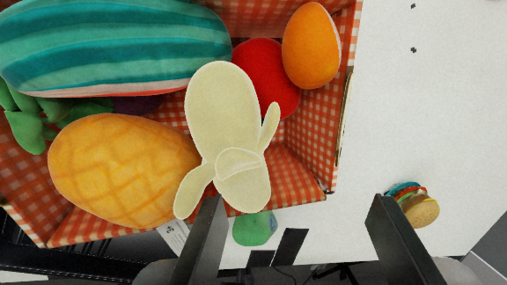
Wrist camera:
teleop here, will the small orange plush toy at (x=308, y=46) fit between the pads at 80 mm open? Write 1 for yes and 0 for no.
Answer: 1
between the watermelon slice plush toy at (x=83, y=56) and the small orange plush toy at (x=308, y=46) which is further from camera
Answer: The small orange plush toy.
